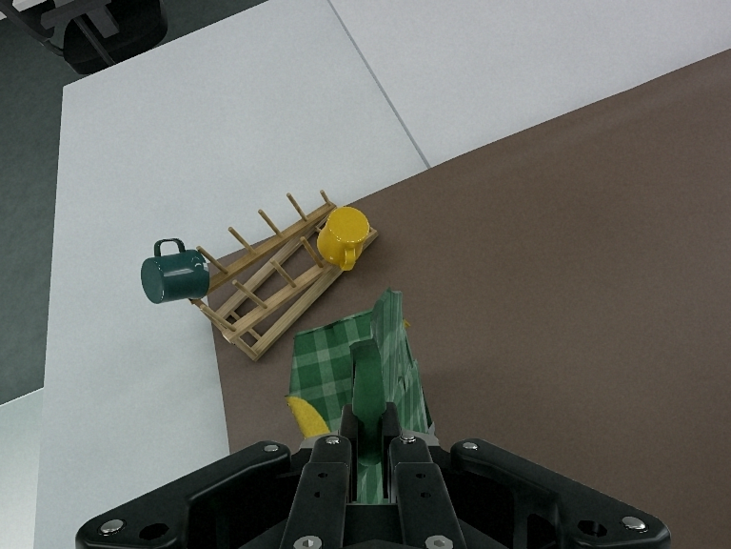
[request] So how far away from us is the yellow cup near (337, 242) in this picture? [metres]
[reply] around 0.710 m
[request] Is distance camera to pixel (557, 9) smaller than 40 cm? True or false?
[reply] false
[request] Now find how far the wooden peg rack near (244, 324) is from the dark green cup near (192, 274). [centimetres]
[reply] around 10.3 cm
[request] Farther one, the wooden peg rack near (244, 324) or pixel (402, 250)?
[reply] pixel (402, 250)
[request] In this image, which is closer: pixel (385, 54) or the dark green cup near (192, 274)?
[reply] the dark green cup near (192, 274)
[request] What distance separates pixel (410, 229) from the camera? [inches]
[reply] around 32.0 in
